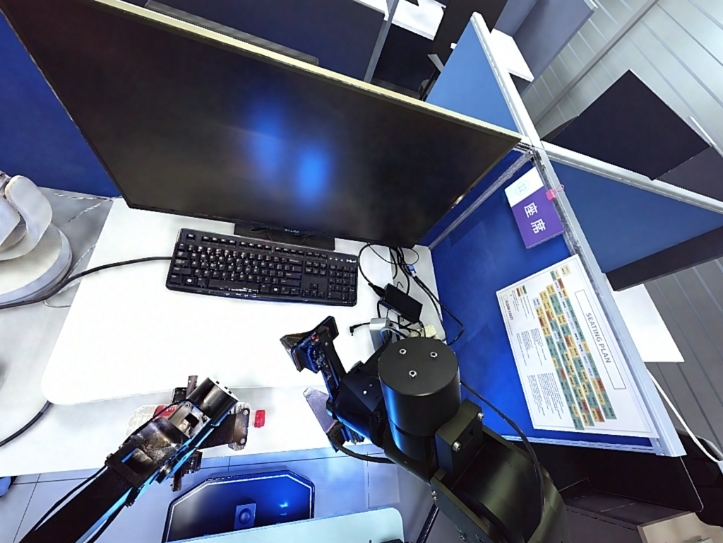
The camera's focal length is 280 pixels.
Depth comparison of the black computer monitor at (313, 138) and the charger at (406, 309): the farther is the charger.
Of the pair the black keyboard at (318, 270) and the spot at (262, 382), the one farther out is the black keyboard at (318, 270).
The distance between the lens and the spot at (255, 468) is 1140 mm.
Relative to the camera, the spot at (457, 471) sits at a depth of 199 mm.
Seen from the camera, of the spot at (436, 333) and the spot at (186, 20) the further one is the spot at (436, 333).
